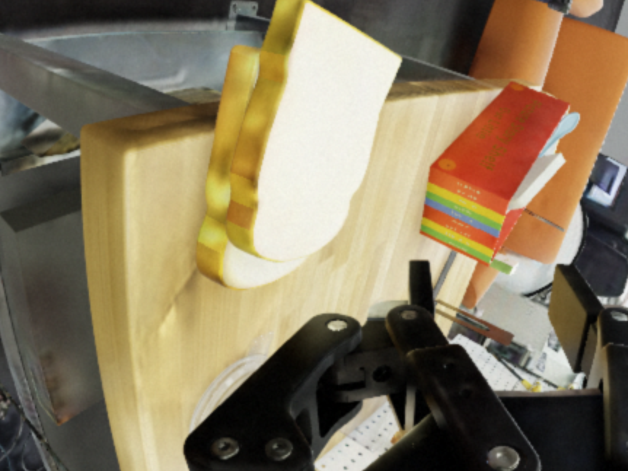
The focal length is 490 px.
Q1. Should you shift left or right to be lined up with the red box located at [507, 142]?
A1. right

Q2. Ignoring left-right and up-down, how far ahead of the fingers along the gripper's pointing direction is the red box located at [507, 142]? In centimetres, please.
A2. 42.5

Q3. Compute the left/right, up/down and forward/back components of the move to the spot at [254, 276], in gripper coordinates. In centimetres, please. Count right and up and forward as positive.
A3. (-11.8, -4.2, 8.7)

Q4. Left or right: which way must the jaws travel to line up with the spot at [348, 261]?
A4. left

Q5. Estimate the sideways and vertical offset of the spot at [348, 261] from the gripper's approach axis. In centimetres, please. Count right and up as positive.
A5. (-8.5, -10.0)

